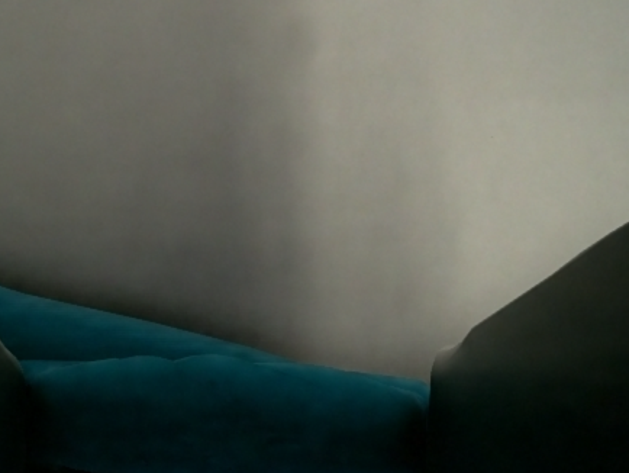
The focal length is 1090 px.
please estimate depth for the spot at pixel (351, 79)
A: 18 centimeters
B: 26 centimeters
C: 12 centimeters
C
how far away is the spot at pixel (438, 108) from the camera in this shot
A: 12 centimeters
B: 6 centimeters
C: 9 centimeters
A
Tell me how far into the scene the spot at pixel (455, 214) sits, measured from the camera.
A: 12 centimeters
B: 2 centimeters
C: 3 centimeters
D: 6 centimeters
A
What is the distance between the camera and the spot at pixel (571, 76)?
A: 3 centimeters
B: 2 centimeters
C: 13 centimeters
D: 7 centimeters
C
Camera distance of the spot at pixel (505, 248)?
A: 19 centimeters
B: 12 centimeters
B
